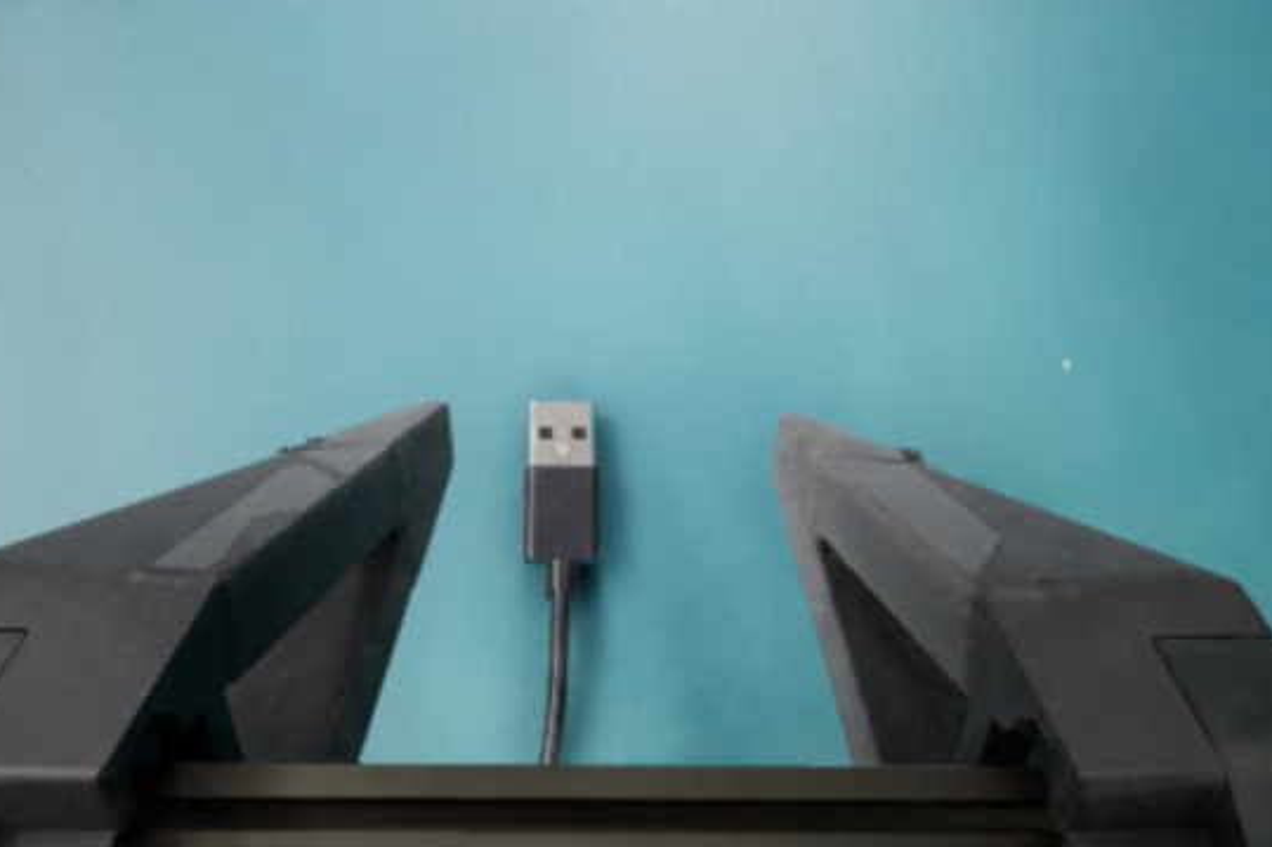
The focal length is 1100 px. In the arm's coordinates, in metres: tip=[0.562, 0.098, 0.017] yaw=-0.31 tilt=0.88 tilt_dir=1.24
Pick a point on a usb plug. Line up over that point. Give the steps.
Usb plug: at (577, 517)
Where the gripper would land: (611, 500)
Offset right in the image ~ -0.007 m
Offset up in the image ~ -0.005 m
Image right, in the arm's axes = (cos(yaw), sin(yaw)) = (cos(-0.31), sin(-0.31)) = (0.952, -0.305)
Image up, in the arm's axes = (-sin(yaw), cos(yaw)) = (0.305, 0.952)
Move = offset right * image right + offset up * image up = -0.007 * (0.952, -0.305) + (-0.005) * (0.305, 0.952) = (-0.008, -0.003) m
Goal = tip + move = (0.562, 0.098) + (-0.008, -0.003) = (0.554, 0.095) m
Length of the move = sqrt((-0.008)**2 + (-0.003)**2) = 0.009 m
Lined up before the move (within 0.02 m)? 0.009 < 0.02, so yes
